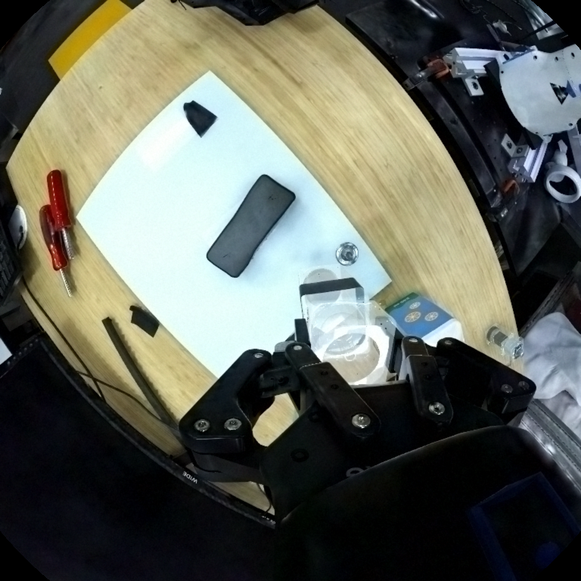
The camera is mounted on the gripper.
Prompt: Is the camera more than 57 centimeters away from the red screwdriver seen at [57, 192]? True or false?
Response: False.

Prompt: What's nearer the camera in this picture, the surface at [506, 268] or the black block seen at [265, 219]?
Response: The black block seen at [265, 219].

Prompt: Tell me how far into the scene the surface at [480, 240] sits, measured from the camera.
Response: 33.9 centimeters.

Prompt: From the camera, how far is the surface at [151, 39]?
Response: 22.8 centimeters.

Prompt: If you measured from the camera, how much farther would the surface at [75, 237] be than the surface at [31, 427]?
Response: 12.0 centimeters.

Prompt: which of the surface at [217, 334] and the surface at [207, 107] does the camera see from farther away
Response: The surface at [217, 334].

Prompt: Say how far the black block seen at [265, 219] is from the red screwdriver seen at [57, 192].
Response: 34.2 centimeters.

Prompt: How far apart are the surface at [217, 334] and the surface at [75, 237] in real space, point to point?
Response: 29.0 centimeters.

